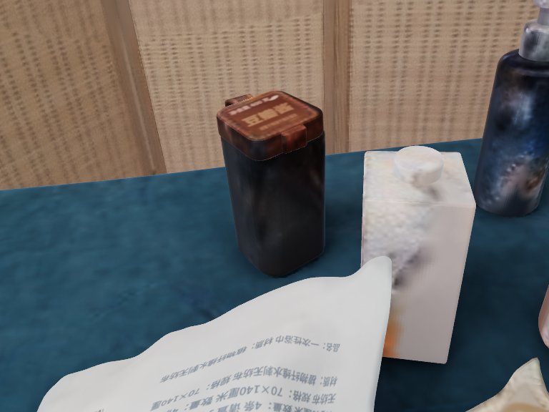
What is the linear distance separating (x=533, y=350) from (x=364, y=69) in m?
0.980

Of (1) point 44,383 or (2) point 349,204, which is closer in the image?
(1) point 44,383

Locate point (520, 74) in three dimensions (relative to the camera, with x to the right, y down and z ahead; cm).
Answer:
(16.7, -8.9, 36.3)

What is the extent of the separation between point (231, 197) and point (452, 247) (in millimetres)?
166

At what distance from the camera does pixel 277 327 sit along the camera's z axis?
228mm

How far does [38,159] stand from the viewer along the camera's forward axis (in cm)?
118.1

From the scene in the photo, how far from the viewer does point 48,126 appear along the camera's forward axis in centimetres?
117.0

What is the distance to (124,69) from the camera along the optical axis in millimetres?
1255

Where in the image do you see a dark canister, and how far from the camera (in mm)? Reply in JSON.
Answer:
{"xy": [259, 139], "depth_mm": 318}

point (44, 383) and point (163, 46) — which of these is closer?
point (44, 383)

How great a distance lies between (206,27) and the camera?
1194 millimetres

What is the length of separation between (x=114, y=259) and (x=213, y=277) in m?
0.085

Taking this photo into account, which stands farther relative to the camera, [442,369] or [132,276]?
[132,276]

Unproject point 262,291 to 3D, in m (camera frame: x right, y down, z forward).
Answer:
(-0.008, 0.061, 0.384)

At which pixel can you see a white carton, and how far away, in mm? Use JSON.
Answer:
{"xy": [417, 239], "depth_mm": 271}

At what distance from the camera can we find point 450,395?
308 millimetres

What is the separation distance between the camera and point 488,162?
415 millimetres

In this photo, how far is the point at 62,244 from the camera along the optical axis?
44.2cm

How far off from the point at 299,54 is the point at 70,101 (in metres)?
0.522
